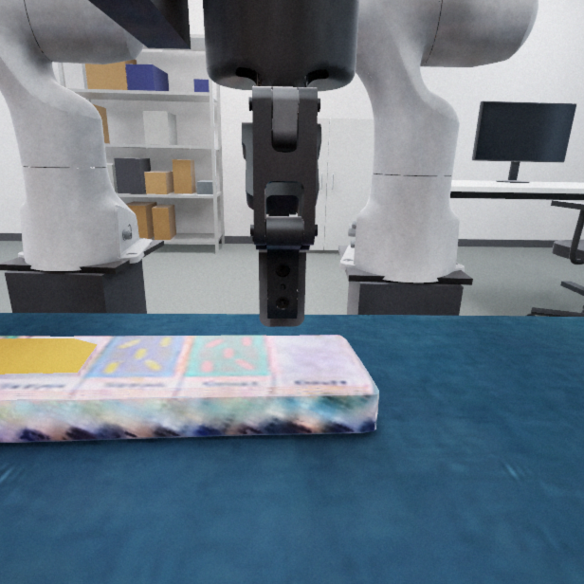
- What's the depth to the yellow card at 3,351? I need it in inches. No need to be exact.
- About 10 inches.
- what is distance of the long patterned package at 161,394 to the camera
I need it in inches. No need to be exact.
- About 9 inches.
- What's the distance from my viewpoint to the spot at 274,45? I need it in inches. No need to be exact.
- About 7 inches.
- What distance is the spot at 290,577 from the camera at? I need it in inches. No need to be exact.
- About 6 inches.
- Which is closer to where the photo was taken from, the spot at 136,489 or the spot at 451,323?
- The spot at 136,489.
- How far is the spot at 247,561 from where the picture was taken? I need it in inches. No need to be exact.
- About 7 inches.
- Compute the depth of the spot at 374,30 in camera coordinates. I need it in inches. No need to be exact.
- About 19 inches.
